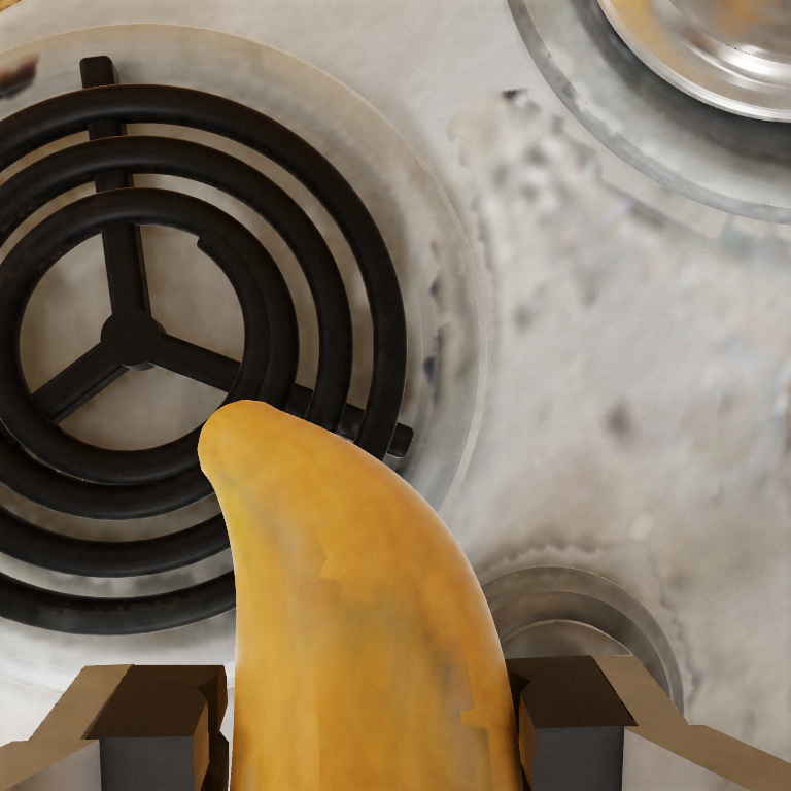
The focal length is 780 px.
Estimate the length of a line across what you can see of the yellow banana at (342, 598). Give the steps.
Actual size ≈ 2.5 cm
Endpoints: (235, 609), (479, 586)
Apparent size = √((479 - 235)² + (609 - 586)²) = 245 px
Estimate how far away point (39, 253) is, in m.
0.137
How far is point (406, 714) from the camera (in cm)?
6.8
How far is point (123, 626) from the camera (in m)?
0.132
